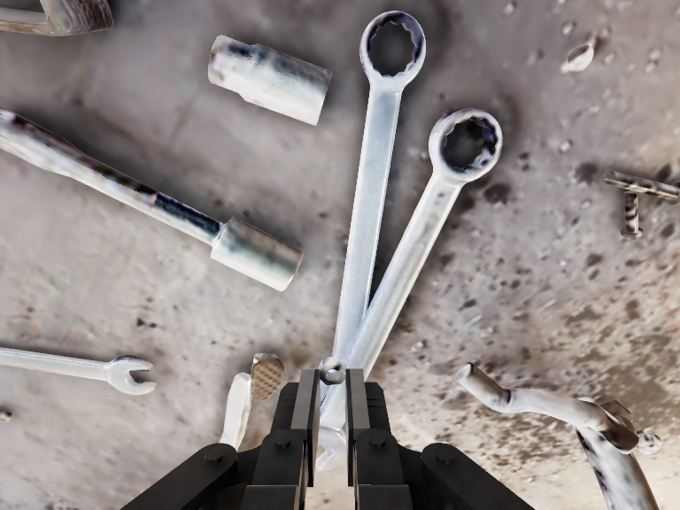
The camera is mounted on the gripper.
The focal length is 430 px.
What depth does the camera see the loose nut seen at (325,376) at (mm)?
165 millimeters
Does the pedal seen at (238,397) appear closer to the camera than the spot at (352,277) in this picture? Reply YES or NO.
NO
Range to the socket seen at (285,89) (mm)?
154 millimeters
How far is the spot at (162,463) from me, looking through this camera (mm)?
290 millimeters
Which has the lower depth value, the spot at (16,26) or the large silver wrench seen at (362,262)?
the spot at (16,26)
